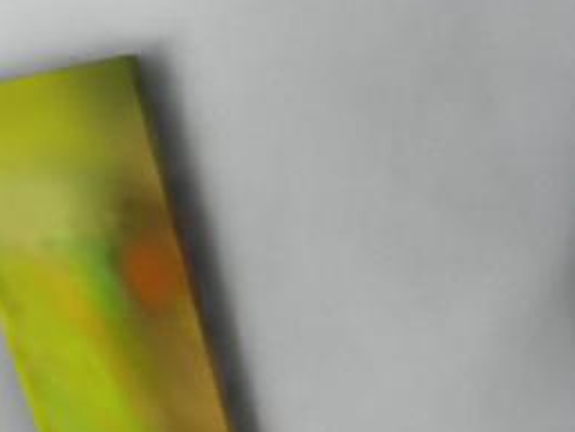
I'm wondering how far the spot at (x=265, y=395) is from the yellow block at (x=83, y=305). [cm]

5.5

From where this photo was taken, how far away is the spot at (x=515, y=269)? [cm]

28.5

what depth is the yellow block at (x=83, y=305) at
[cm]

29.1

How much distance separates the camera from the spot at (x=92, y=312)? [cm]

29.2

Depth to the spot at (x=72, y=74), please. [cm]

27.2

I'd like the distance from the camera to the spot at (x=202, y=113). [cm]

28.5

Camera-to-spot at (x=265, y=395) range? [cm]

30.7

